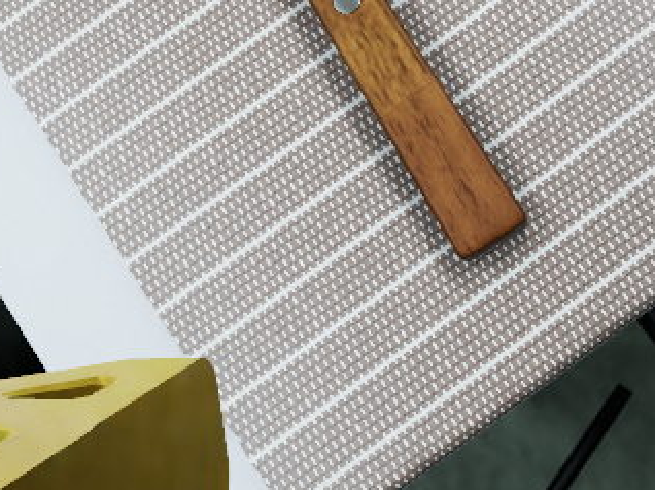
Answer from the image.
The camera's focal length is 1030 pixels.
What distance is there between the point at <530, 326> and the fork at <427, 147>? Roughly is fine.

4 cm.

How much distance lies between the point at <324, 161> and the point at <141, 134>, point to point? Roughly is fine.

4 cm.

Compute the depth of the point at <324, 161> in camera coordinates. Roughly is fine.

23 cm.

